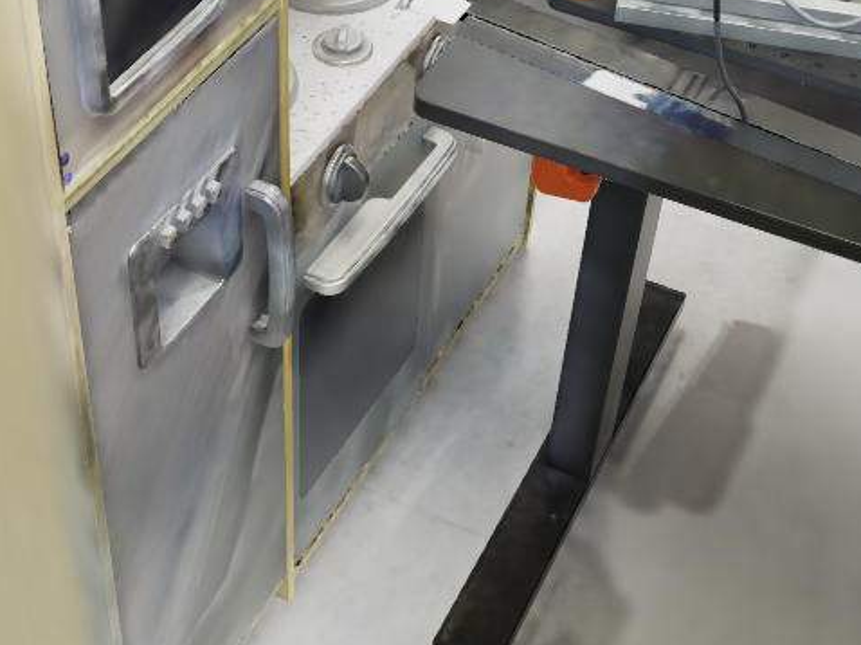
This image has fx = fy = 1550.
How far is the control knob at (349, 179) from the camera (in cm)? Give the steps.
Actual size: about 4.5 cm
Endpoints: (349, 149), (349, 201)
Size in the image = 201 - 149 = 52 px
Depth = focal length * actual size / size in the image = 1550 * 4.5 / 52 = 134.1 cm
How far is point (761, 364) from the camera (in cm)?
188.8
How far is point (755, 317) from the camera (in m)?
1.95
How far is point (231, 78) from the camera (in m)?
1.08
